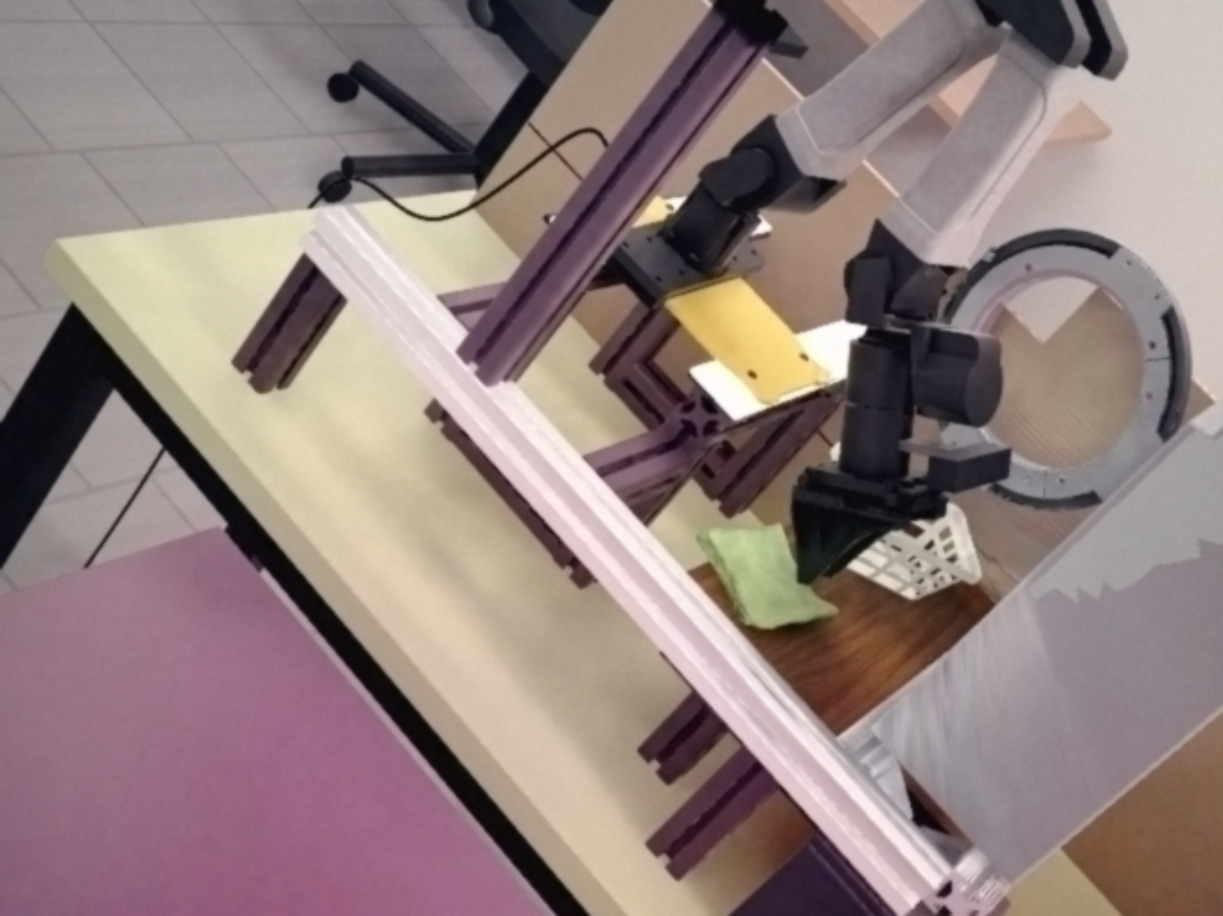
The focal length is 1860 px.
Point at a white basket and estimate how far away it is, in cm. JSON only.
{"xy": [879, 555], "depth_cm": 167.2}
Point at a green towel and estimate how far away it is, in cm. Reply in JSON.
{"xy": [751, 575], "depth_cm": 149.8}
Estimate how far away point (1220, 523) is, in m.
1.229
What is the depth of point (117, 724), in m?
1.184
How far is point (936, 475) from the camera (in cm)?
140.7
